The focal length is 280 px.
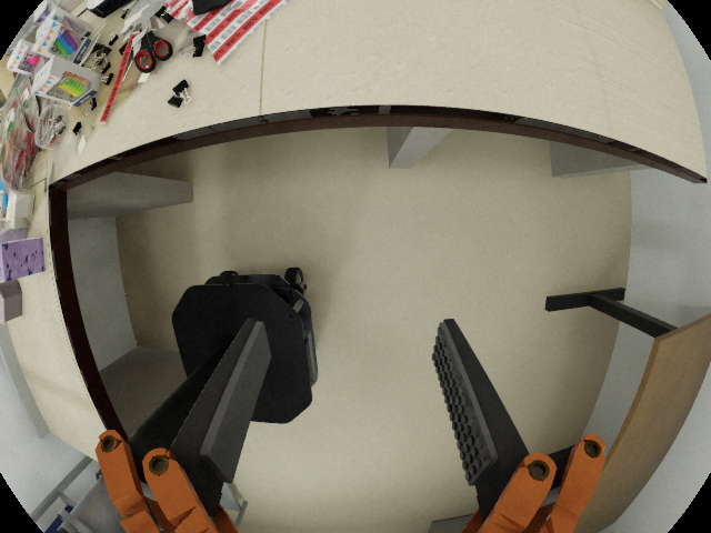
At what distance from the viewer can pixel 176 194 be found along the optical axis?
3.242ft

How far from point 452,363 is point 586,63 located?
0.607 meters

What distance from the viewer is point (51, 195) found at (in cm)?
36.5

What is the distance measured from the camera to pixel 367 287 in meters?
1.184

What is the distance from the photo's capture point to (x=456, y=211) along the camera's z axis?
1120mm

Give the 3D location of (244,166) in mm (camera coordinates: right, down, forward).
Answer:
(-475, -432, 1102)

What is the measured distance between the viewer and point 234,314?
792 millimetres

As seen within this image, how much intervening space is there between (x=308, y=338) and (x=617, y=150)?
38.19 inches

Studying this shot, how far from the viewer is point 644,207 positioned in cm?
96.7

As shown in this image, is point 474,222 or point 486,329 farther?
point 486,329

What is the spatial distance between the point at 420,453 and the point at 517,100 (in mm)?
1682

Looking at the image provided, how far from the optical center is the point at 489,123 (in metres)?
0.348

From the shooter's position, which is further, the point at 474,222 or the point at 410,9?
the point at 474,222

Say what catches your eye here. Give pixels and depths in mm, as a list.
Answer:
- toy box [87, 91]: 300 mm
- purple box [36, 251]: 359 mm

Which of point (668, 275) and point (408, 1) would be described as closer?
point (408, 1)

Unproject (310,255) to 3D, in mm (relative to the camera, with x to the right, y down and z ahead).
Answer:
(-187, -44, 1165)

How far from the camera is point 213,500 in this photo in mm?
54

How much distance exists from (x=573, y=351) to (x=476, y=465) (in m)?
1.740
